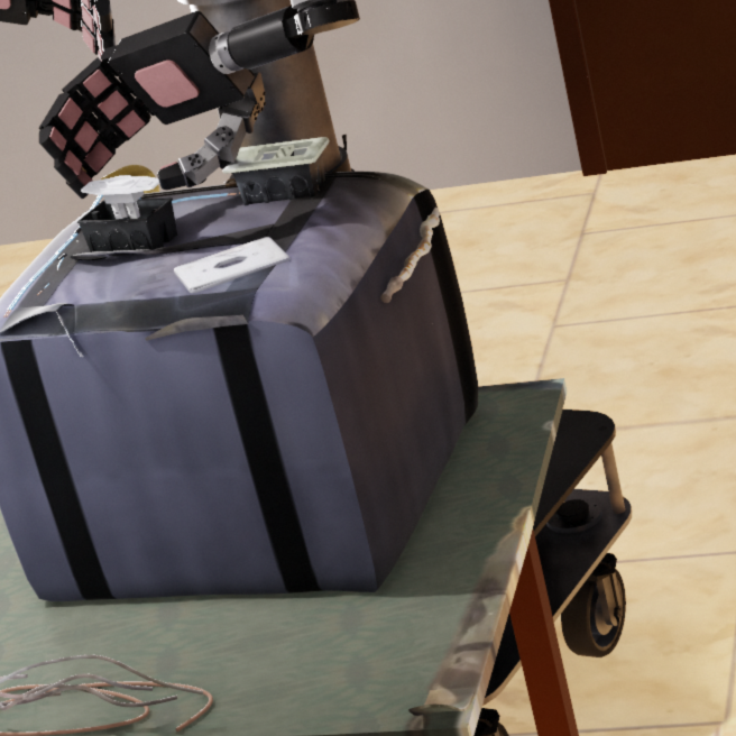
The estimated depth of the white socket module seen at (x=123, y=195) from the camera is 8.5 feet.
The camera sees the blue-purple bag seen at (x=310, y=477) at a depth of 8.2 feet.
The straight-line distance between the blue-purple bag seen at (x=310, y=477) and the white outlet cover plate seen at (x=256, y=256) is 0.9 feet.
